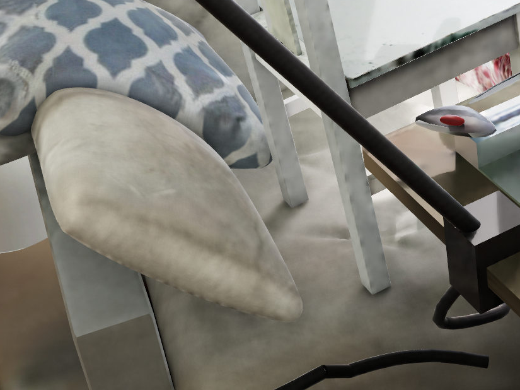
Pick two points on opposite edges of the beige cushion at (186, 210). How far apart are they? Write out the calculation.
Actual size ≈ 35.0 cm
Opposite edges: (31, 133), (283, 259)
Size in the image = √((283 - 31)² + (259 - 133)²) = 282 px
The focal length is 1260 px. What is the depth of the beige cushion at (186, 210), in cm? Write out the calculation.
Depth = focal length · actual size / size in the image = 1260 · 35.0 / 282 = 156.4 cm
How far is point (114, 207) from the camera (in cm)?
139.1
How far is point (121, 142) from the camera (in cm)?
150.6
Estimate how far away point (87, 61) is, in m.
1.653
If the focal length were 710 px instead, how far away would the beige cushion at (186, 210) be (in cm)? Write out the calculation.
Depth = focal length · actual size / size in the image = 710 · 35.0 / 282 = 88.1 cm
